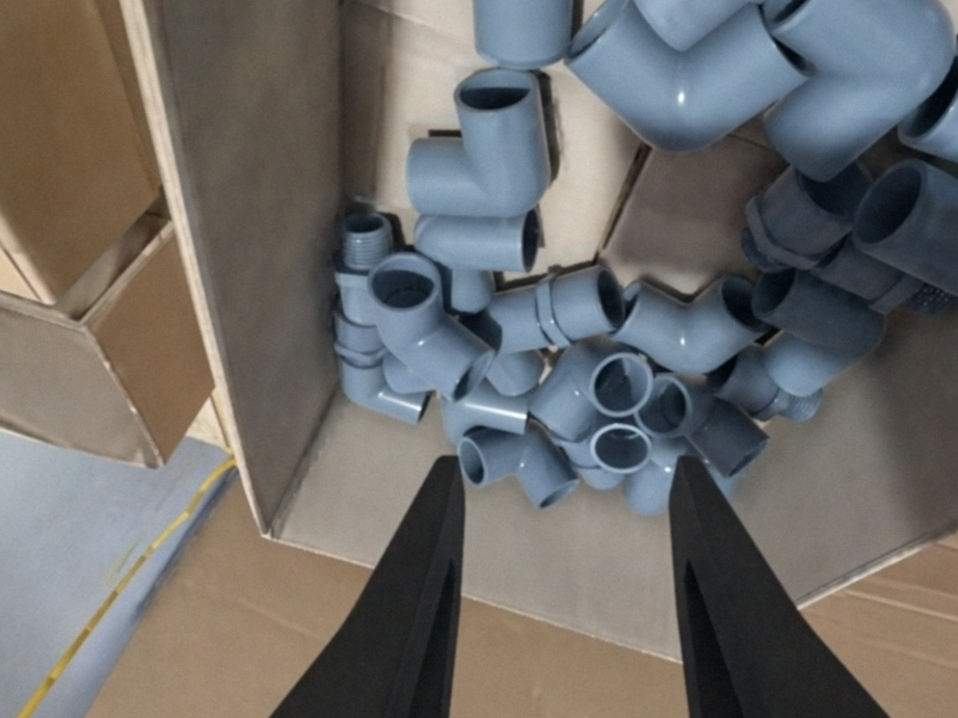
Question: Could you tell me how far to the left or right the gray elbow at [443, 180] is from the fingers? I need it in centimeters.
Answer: left: 3.8

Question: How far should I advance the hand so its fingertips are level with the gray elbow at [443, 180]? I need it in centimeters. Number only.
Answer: 12.6

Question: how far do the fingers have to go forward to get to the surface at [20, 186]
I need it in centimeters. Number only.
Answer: 8.0

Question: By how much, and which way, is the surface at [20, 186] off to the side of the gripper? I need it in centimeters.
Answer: left: 13.4

